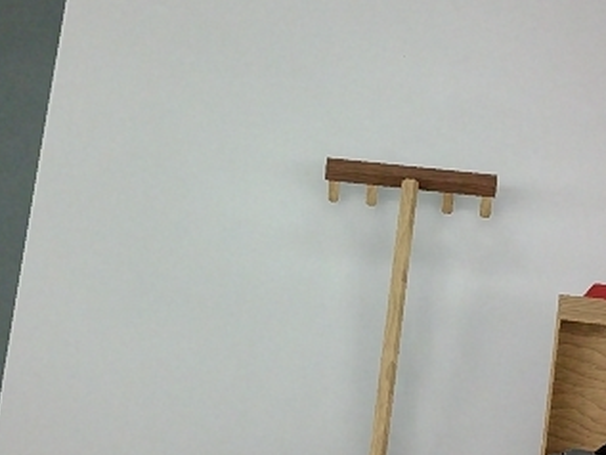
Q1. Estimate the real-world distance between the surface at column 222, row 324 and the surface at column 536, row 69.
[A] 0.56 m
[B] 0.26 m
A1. [B] 0.26 m

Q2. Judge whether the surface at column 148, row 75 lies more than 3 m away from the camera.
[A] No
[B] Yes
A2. [A] No

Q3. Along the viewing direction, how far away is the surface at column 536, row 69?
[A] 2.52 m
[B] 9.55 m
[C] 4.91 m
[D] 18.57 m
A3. [A] 2.52 m

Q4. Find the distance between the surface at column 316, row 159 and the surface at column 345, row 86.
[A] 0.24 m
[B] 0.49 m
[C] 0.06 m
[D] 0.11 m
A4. [C] 0.06 m

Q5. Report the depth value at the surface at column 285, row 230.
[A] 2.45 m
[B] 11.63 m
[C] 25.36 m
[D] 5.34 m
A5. [A] 2.45 m

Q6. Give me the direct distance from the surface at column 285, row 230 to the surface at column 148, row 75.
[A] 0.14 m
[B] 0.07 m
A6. [A] 0.14 m

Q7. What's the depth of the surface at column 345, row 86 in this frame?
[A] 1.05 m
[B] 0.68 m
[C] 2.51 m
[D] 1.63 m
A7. [C] 2.51 m

